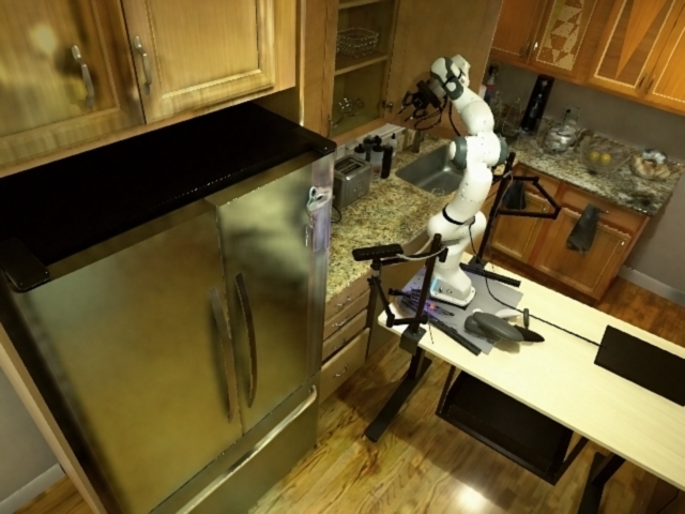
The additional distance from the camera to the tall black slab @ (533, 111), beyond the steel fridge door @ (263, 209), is 7.2 feet.
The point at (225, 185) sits 4.2 feet from the camera.
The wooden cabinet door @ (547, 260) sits 11.7 feet from the camera.
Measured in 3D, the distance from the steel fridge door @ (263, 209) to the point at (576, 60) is 9.0 feet.
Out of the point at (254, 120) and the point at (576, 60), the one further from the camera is the point at (576, 60).
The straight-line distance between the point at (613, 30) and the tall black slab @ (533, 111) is 2.4 feet.
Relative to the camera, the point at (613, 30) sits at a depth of 9.6 feet.
